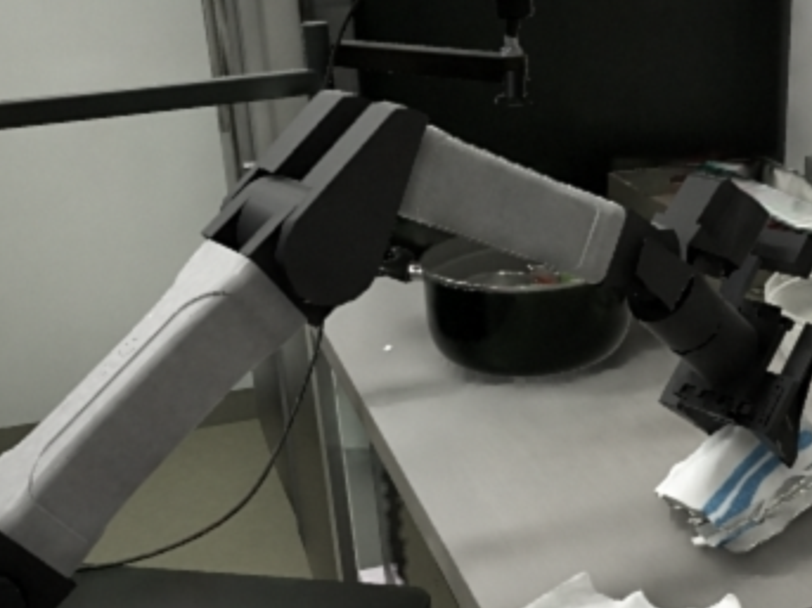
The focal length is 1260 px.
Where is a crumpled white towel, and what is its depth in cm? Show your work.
Pixel: (730, 486)
Edge pixels: (718, 430), (788, 522)
Apparent size = √((788 − 718)² + (522 − 430)²) = 116 px
Physical size ≈ 10.4 cm
Depth = focal length × physical size / apparent size = 1260 × 10.4 / 116 = 113.0 cm
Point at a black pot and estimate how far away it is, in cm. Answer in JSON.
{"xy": [536, 334], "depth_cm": 136.9}
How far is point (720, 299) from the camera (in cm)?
95.4
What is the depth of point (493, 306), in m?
1.359
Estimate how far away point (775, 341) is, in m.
0.989
